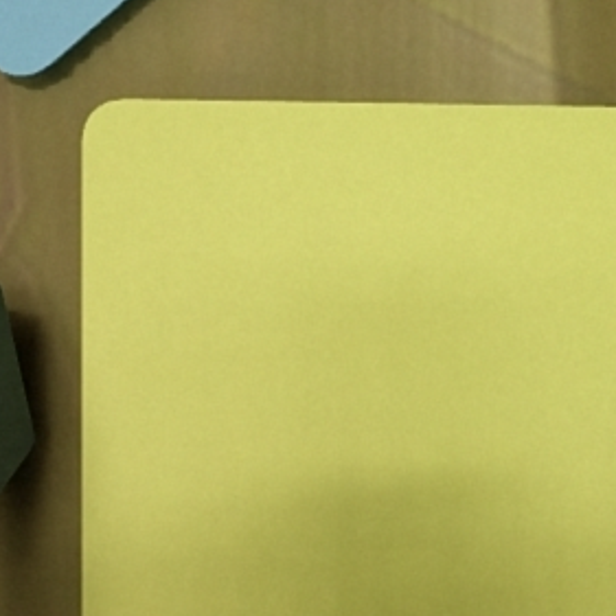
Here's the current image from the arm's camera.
| camera depth of the yellow card near 421,432 (centimetres) | 8.8 |
| pixel 586,20 / the yellow card near 421,432 distance (centimetres) | 6.0 |
| sensor-to-pixel 586,20 distance (centimetres) | 9.1 |
| pixel 323,599 depth (from camera) (centimetres) | 8.8 |
| pixel 408,411 range from camera (centimetres) | 8.8 |
| pixel 66,424 depth value (centimetres) | 8.9 |
| pixel 603,454 distance from viewpoint (centimetres) | 8.9 |
